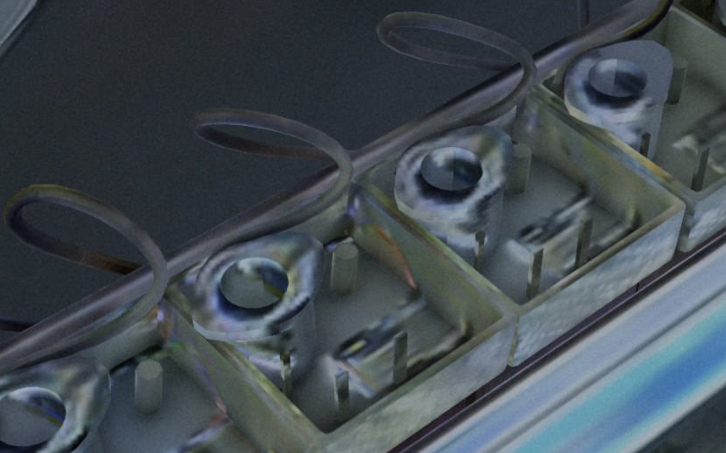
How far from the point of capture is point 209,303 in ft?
0.894

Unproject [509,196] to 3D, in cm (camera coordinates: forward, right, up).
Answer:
(32.2, 3.3, 0.7)

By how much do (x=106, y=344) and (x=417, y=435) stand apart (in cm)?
6.4

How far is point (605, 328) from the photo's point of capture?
0.297 metres

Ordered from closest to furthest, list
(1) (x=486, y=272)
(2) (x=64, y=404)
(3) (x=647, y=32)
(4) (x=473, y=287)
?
1. (2) (x=64, y=404)
2. (4) (x=473, y=287)
3. (1) (x=486, y=272)
4. (3) (x=647, y=32)

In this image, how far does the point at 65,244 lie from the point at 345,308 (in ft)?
0.193

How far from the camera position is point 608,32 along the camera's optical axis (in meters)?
0.368

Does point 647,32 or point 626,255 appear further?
point 647,32

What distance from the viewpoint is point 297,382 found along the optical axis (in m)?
0.285

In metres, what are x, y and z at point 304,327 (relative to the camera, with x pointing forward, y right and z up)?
(0.277, -0.011, -0.019)

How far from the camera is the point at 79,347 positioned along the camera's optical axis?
0.271 metres

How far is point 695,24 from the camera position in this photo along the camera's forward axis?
344 millimetres

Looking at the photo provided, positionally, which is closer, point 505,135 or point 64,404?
point 64,404

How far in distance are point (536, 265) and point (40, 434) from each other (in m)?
0.103

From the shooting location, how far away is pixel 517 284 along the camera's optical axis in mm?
303

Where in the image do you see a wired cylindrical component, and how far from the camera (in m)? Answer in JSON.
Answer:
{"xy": [24, 414], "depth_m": 0.264}

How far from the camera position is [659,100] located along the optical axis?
31.5cm
